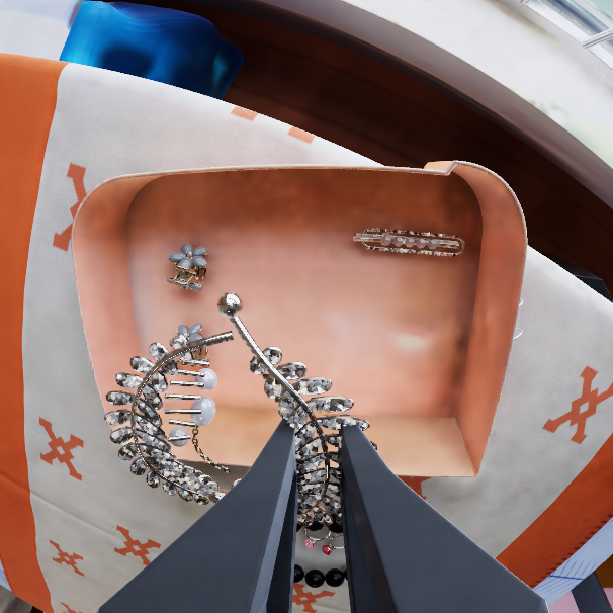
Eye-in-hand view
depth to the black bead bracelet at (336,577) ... 25.1 centimeters
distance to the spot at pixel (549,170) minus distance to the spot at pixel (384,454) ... 63.2 centimeters
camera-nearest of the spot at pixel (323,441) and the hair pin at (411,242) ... The spot at pixel (323,441)
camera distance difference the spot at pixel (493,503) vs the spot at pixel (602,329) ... 4.7 centimeters
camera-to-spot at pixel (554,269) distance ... 17.8 centimeters
